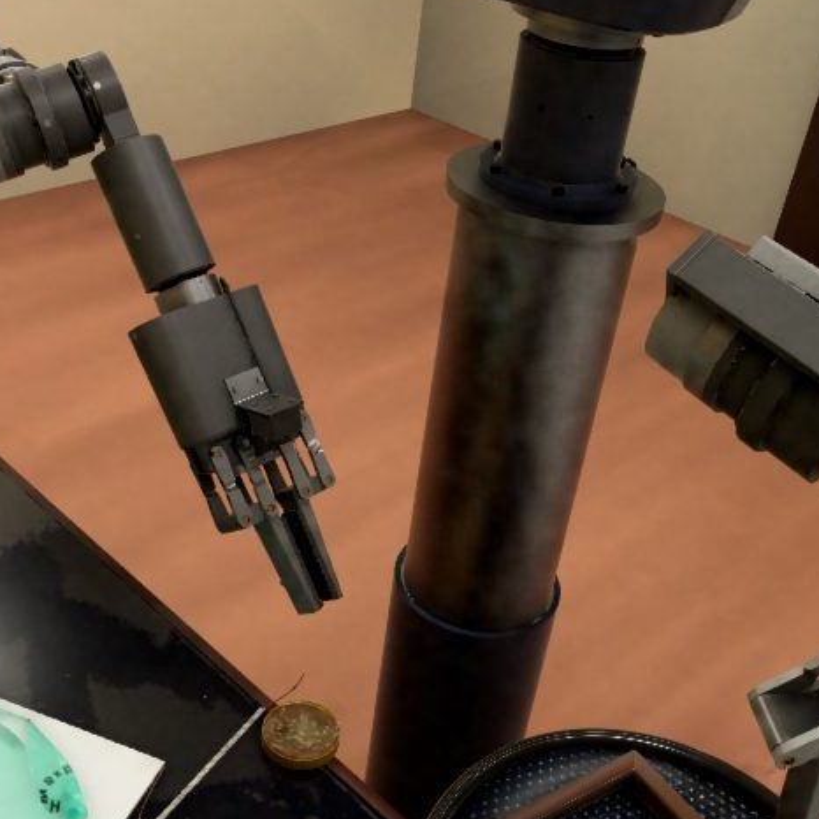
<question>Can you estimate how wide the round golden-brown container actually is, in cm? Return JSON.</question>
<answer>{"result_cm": 5.2}</answer>
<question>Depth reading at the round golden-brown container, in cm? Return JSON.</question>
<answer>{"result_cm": 76.3}</answer>
